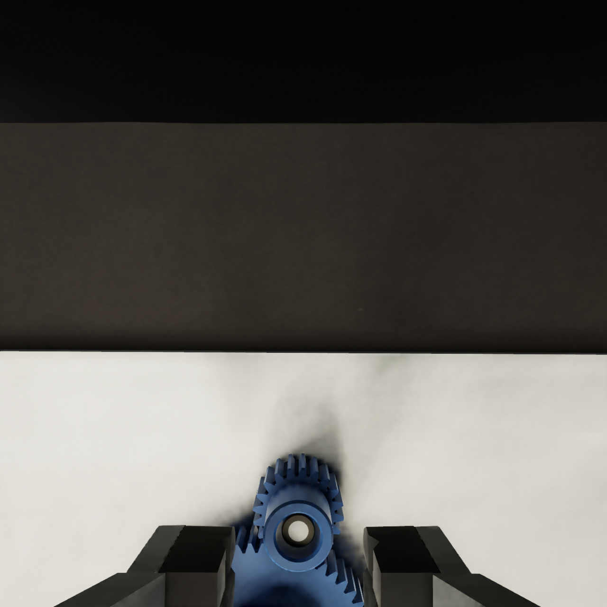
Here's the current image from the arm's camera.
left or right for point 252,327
left
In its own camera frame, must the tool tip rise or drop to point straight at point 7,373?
up
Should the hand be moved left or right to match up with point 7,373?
left
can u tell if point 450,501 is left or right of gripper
right
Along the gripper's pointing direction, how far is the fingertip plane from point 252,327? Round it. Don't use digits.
three centimetres
